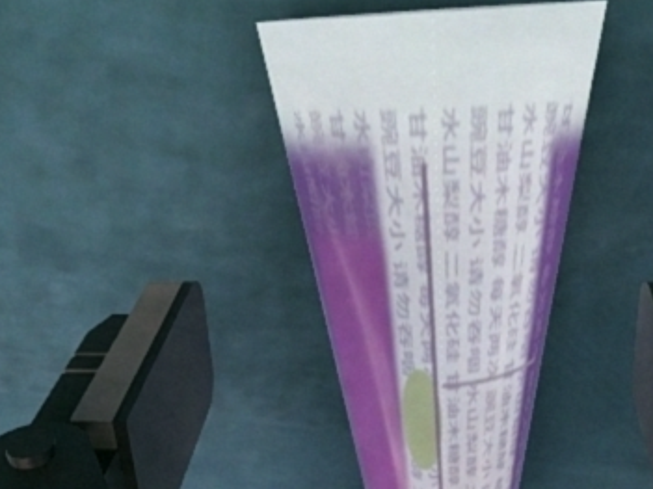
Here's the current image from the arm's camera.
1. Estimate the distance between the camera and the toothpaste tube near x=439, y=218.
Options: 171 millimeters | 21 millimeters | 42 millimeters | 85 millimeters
171 millimeters
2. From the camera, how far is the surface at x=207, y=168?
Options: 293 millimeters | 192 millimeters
192 millimeters
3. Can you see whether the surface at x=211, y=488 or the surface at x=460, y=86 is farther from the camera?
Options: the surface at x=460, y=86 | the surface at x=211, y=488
the surface at x=211, y=488
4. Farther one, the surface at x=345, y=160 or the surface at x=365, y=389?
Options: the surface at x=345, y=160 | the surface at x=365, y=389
the surface at x=365, y=389
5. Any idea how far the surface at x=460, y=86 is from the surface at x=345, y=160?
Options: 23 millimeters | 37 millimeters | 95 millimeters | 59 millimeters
23 millimeters
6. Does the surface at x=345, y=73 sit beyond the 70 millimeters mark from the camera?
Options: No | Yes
Yes
